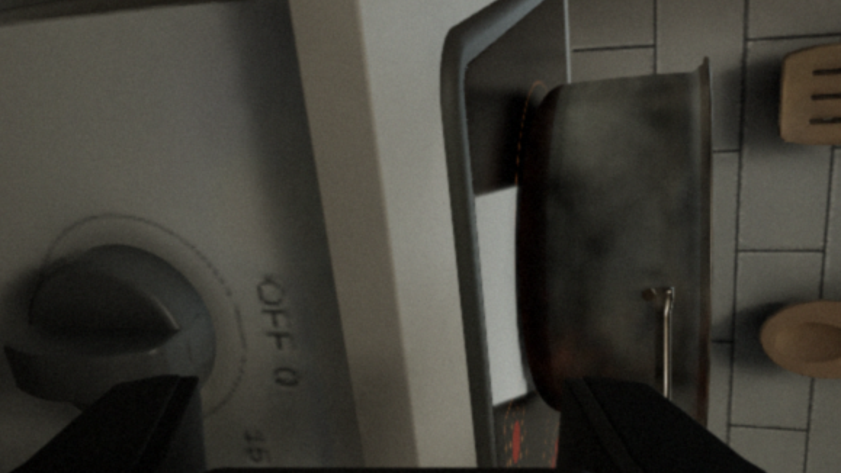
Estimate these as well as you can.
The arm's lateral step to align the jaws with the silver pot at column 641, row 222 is 0.070 m to the right.
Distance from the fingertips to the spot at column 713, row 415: 0.364 m.
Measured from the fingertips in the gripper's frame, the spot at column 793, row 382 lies 0.208 m to the right, 0.131 m down and 0.264 m forward.
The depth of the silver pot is 0.224 m.
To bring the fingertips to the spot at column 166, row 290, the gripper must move 0.044 m to the left, 0.003 m up and 0.051 m forward.
